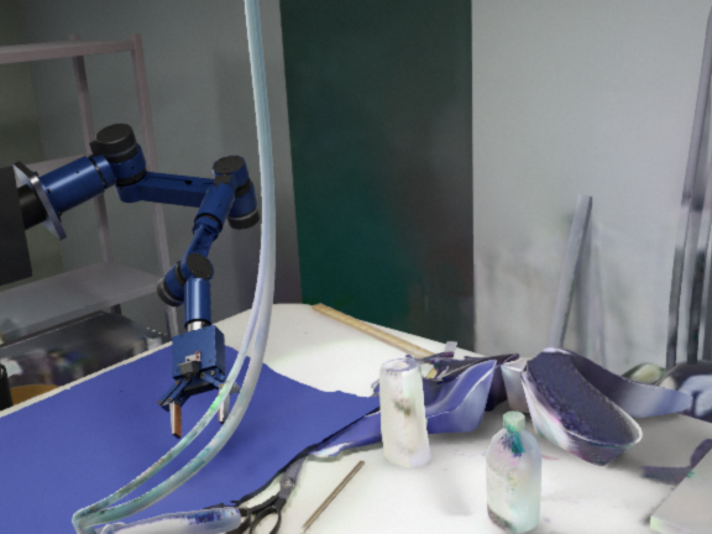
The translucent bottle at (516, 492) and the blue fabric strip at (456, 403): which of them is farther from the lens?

It's the blue fabric strip.

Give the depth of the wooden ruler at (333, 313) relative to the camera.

Depth: 2.10 metres.

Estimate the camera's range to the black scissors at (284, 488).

Its depth is about 1.38 metres.

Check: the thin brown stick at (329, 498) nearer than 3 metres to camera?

Yes.

